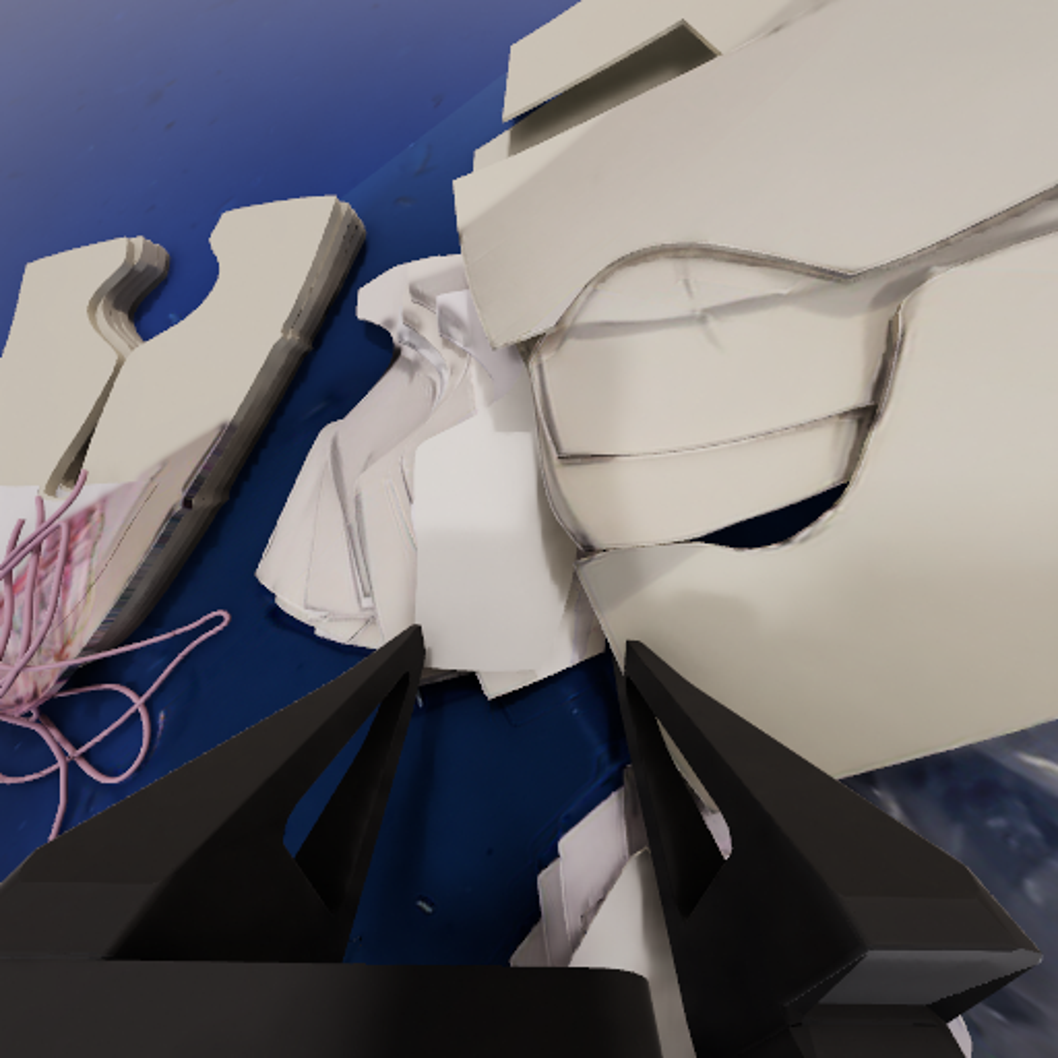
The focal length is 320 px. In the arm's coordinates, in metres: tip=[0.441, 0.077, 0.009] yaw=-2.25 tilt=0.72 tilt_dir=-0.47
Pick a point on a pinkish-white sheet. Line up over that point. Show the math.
Pinkish-white sheet: pixel (451, 412)
Going straight down, the gripper lands at: (525, 637)
Gap right in the image ≈ -0.036 m
Gap up in the image ≈ 0.097 m
Image right, in the arm's axes = (cos(yaw), sin(yaw)) = (cos(-2.25), sin(-2.25)) = (-0.628, -0.778)
Image up, in the arm's axes = (-sin(yaw), cos(yaw)) = (0.778, -0.628)
Move = gap right * image right + gap up * image up = -0.036 * (-0.628, -0.778) + 0.097 * (0.778, -0.628) = (0.098, -0.033) m
New position = tip + move = (0.441, 0.077) + (0.098, -0.033) = (0.539, 0.044) m
Length of the move = sqrt(0.098^2 + (-0.033)^2) = 0.103 m
Already lined up (within 0.02 m)? 0.103 >= 0.02, so no
